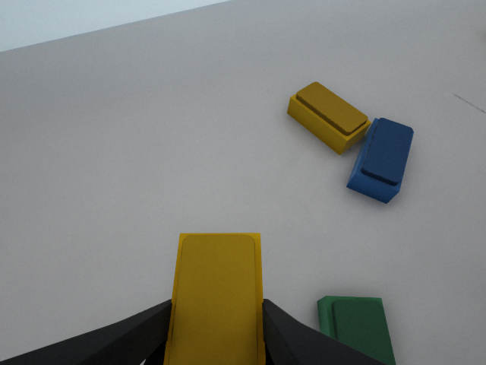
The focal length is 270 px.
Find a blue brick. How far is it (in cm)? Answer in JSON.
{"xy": [387, 148], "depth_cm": 20.3}
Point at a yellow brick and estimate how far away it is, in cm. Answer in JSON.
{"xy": [341, 119], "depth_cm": 21.8}
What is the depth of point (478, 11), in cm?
36.0
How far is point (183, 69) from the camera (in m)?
0.283
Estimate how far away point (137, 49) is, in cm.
30.0
